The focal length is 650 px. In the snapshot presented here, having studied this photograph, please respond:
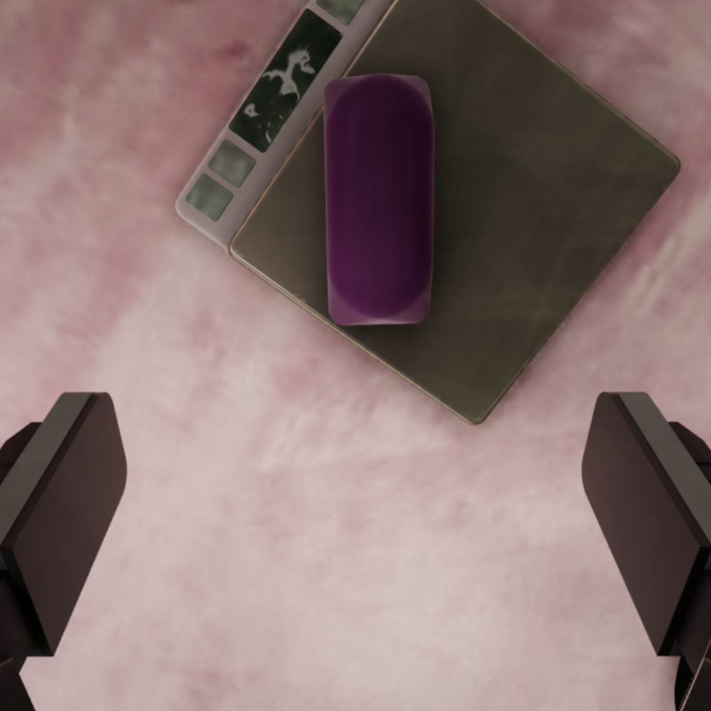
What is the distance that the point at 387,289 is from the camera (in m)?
0.15

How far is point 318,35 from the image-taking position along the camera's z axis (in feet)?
0.61

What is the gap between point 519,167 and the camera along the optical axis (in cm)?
18.7

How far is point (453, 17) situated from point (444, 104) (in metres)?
0.02

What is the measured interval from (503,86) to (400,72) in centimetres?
2.9

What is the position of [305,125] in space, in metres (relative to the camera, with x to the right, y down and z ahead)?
(-0.015, -0.068, 0.191)

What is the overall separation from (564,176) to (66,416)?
148 millimetres

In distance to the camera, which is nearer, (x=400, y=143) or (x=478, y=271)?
(x=400, y=143)

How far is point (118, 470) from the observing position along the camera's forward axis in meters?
0.12

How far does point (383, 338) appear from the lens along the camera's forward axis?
195mm

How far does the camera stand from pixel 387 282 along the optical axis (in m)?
0.15

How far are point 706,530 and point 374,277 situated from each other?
88 millimetres

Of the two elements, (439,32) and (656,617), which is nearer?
(656,617)

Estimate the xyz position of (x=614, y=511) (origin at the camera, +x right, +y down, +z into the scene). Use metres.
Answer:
(0.043, 0.026, 0.107)

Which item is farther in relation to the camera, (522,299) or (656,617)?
(522,299)

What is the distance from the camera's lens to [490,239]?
19.0 cm

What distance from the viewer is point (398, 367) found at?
0.20 metres
